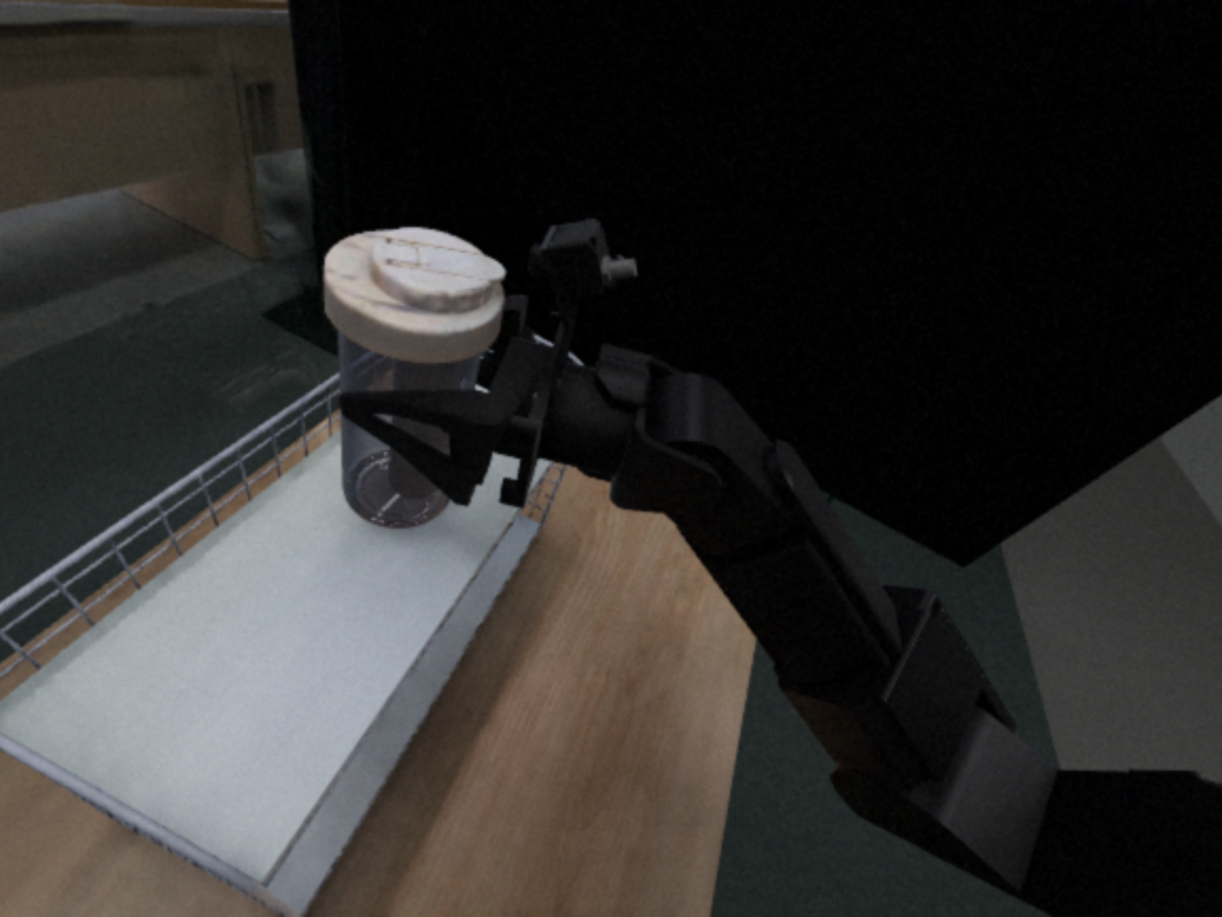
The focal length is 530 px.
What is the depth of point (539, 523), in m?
0.665
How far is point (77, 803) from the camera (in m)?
0.380
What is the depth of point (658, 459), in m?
0.268
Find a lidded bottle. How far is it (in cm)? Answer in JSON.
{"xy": [406, 279], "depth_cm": 23.2}
